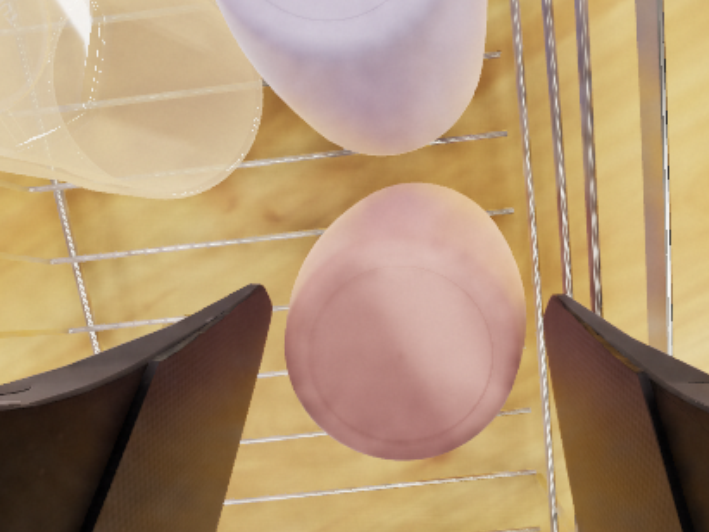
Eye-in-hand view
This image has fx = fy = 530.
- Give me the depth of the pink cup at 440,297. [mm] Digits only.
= 113
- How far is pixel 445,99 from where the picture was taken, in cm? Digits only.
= 15.7
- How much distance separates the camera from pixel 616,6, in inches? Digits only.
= 8.6
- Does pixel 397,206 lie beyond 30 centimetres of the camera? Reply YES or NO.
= NO
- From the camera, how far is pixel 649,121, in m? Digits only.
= 0.125
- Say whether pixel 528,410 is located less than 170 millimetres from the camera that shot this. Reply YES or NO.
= NO
